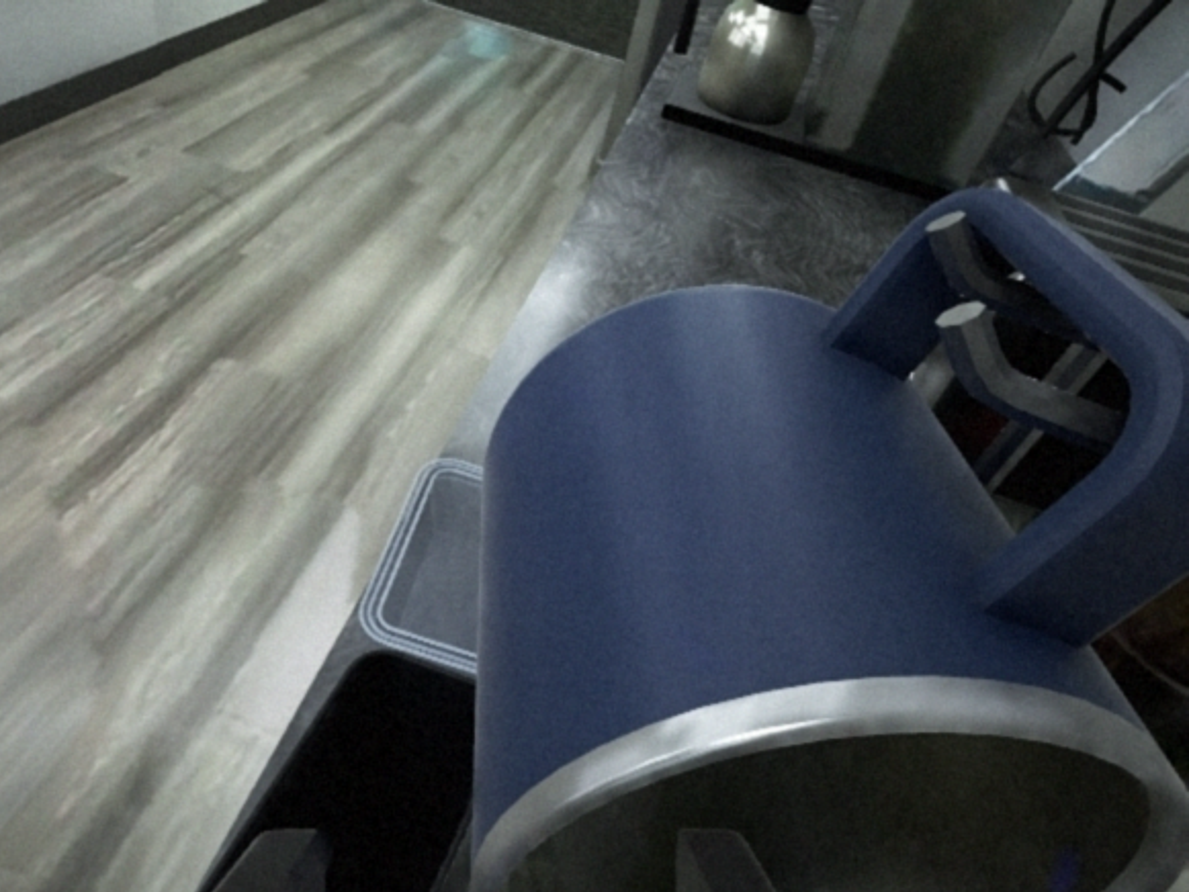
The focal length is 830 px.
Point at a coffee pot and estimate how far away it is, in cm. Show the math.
Location: (768, 84)
Edge pixels: (710, 40), (808, 70)
Apparent span = sqrt((808 - 710)^2 + (70 - 40)^2) = 102 px
True span: about 14.8 cm
Distance = focal length * true span / apparent span = 830 * 14.8 / 102 = 120.4 cm
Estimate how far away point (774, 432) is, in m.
0.113
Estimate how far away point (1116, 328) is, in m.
0.087
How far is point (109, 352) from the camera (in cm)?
182.1
